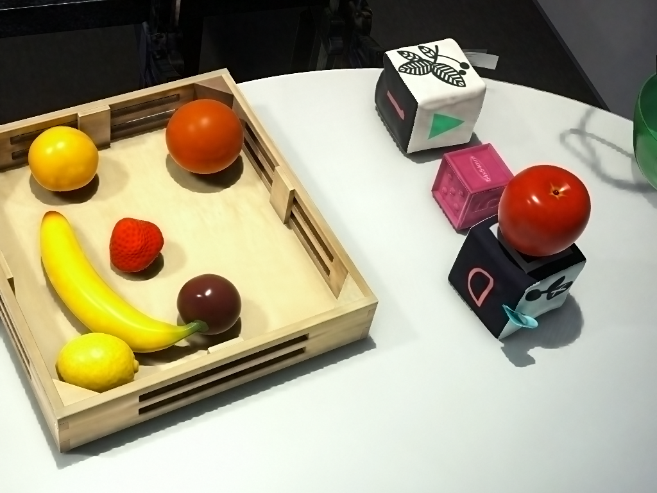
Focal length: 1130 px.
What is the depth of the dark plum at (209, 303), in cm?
93.3
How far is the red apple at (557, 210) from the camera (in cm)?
92.3
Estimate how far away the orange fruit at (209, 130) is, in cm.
105.6
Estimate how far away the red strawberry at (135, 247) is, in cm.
98.1
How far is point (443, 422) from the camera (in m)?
0.952
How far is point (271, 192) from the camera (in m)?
1.054
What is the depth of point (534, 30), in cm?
247.4
